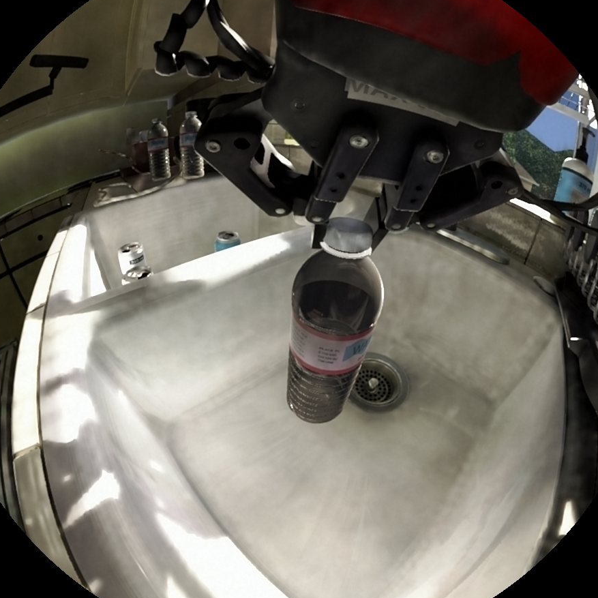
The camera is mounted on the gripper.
What's the distance between pixel (203, 329) and pixel (146, 436)? Measure in centimetres. Answer: 12.5 centimetres
Which one is less deep in the scene, pixel (320, 129) or pixel (342, 563)? Answer: pixel (320, 129)
How far back from the lens is pixel (241, 116)? Measure in centimetres. Answer: 6.6 centimetres
